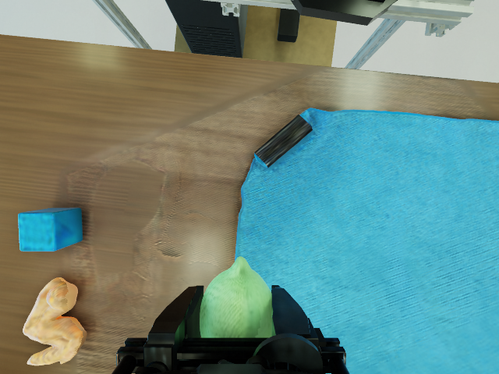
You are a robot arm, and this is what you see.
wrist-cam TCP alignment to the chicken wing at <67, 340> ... left by 0.146 m and down by 0.056 m
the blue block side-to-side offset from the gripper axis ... left by 0.149 m
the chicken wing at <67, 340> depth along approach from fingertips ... 0.046 m
